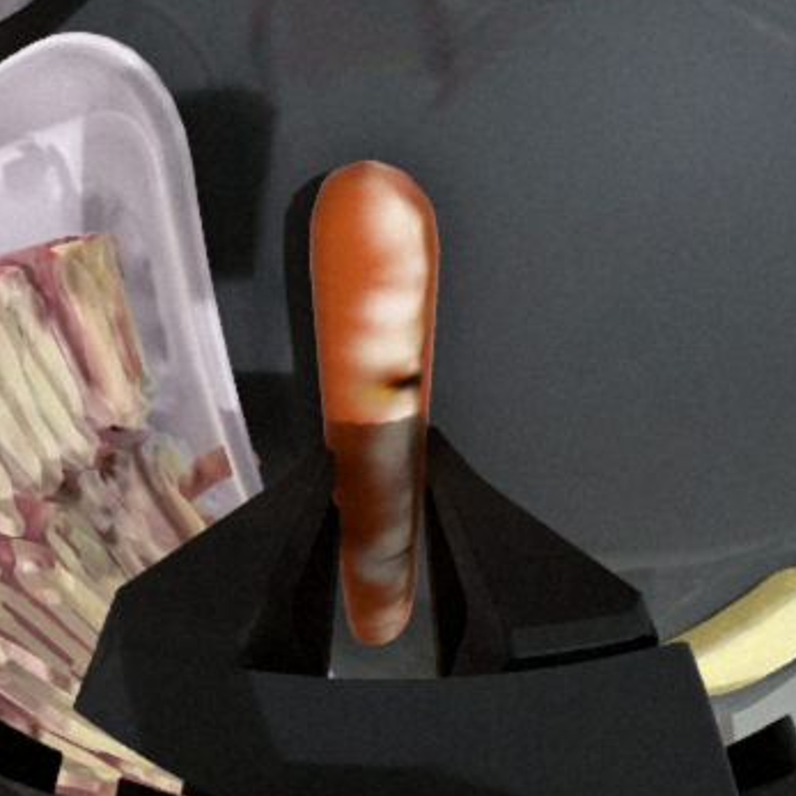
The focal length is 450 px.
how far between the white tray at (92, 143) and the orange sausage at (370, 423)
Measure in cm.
Around 9.6 centimetres.

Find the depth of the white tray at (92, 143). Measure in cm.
Around 8.1 centimetres.

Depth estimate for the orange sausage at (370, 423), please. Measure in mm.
Around 88 millimetres.

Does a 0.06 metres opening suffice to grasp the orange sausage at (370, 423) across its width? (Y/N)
Y.

